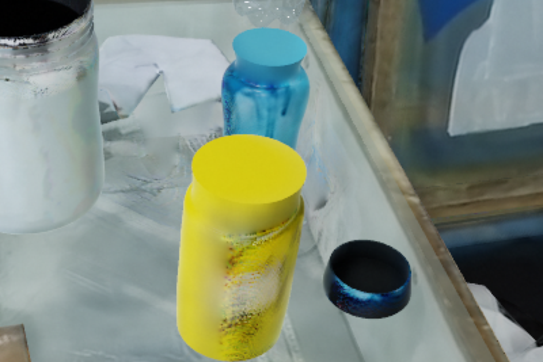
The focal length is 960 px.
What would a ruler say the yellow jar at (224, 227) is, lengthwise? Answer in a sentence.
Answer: End to end, the yellow jar at (224, 227) spans about 0.118 meters.
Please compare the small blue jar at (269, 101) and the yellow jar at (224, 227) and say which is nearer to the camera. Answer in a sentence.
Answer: Between the small blue jar at (269, 101) and the yellow jar at (224, 227), the lens is nearest to the yellow jar.
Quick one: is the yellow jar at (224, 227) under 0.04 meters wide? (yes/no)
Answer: No
